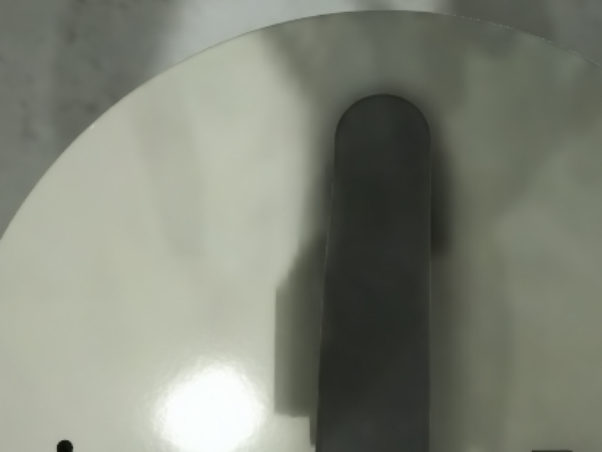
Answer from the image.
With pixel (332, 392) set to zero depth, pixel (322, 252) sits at 31 millimetres.
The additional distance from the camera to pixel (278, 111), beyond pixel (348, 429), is 39 millimetres.
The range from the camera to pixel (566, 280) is 136 millimetres.
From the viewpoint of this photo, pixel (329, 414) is 114 millimetres away.
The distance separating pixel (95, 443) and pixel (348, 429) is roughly 68 millimetres.
